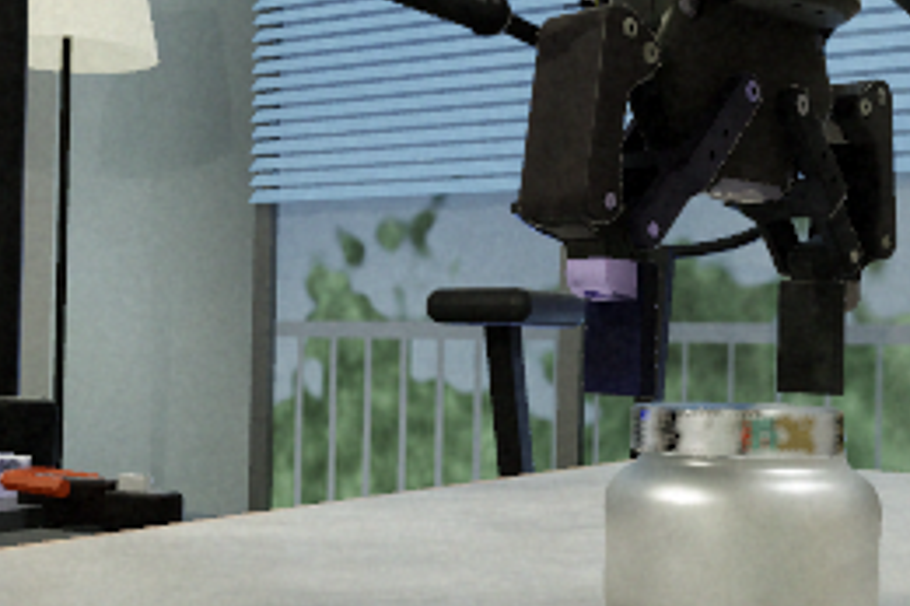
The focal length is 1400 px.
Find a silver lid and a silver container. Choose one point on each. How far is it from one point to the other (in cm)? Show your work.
Silver lid: pixel (656, 432), depth ≈ 40.7 cm
Silver container: pixel (799, 572), depth ≈ 38.4 cm
Gap in the image plane ≈ 5.2 cm
Depth gap = 40.7 - 38.4 = 2.3 cm
Total distance = sqrt(gap in the image plane^2 + depth gap^2) = sqrt(5.2^2 + 2.3^2) = 5.7 cm
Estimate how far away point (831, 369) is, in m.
0.448
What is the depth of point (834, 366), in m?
0.448
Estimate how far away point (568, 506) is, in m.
0.730
